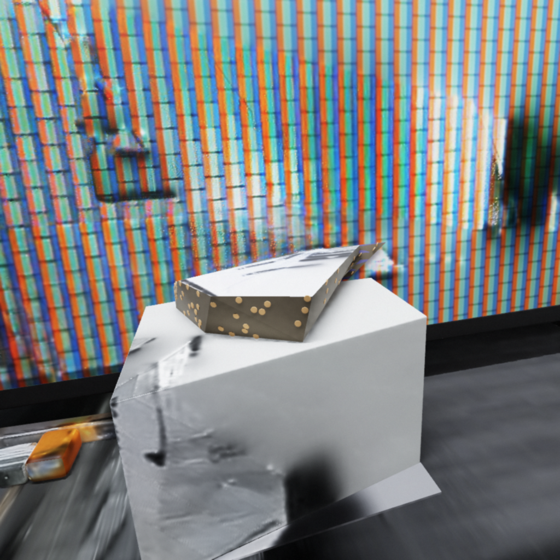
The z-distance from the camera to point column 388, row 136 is 832 millimeters.
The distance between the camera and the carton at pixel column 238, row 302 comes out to 574 millimeters.
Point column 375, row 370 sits 631 millimeters from the camera.
